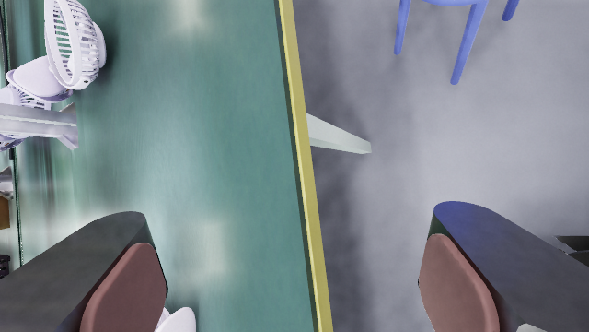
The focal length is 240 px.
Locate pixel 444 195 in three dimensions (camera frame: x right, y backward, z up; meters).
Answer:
(0.540, -0.858, -0.107)

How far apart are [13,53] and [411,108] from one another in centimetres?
127.1

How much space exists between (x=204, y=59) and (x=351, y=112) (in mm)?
762

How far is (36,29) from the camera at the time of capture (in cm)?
61.3

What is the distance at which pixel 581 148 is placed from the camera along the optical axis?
0.704 metres

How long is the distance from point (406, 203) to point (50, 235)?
42.62 inches

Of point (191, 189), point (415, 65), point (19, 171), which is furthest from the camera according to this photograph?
point (415, 65)

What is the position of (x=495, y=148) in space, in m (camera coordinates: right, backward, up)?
(0.667, -0.792, 0.056)

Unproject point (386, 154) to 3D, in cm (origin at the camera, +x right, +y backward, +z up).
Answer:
(36.5, -94.2, 4.5)

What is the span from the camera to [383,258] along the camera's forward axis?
95.3cm

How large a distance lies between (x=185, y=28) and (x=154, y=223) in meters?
0.309

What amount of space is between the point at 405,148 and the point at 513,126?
32.4cm

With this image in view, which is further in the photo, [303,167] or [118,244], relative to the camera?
[303,167]

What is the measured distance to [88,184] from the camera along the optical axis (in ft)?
1.590

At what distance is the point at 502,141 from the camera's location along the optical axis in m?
0.784

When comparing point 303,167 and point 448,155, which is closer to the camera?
point 303,167

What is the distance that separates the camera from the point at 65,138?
1.586ft

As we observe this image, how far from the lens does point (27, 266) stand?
2.53 inches

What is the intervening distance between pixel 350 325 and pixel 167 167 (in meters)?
1.026

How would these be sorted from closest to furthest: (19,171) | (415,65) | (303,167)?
(303,167) → (19,171) → (415,65)

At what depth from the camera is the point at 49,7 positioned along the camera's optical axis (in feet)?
1.338

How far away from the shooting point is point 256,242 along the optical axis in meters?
0.302

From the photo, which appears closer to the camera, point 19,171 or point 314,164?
point 19,171
